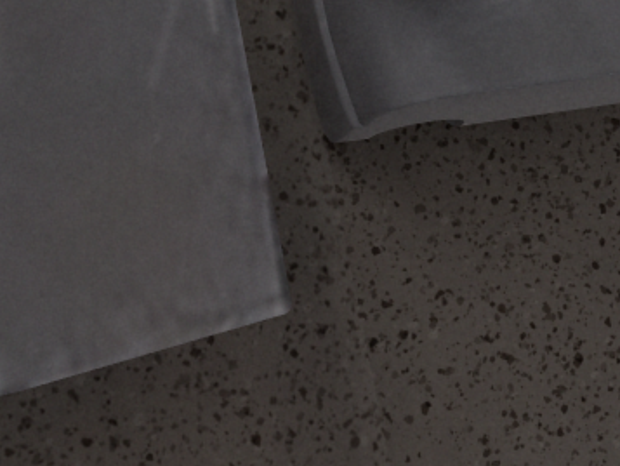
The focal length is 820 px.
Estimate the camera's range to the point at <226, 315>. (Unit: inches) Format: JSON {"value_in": 11.2}
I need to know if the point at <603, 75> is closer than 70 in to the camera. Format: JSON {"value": true}
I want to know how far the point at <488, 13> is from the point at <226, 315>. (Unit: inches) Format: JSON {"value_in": 27.4}
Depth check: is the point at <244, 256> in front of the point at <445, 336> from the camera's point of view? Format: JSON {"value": true}
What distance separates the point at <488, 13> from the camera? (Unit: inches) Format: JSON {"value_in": 34.9}
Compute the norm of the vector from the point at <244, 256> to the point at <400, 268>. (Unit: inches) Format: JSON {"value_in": 36.5}
